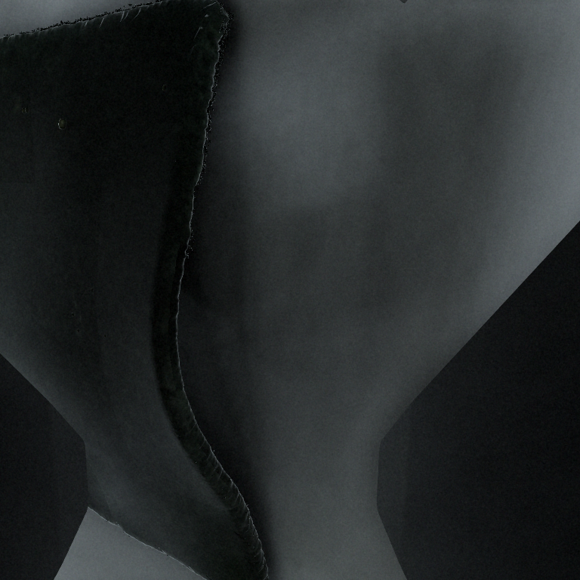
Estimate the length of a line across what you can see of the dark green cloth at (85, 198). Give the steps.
Actual span ≈ 14.2 cm
Endpoints: (75, 21), (105, 520)
Span in the image = √((105 − 75)² + (520 − 21)²) = 500 px
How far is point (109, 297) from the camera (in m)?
0.117
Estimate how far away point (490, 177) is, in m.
0.084
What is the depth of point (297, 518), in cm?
13.1
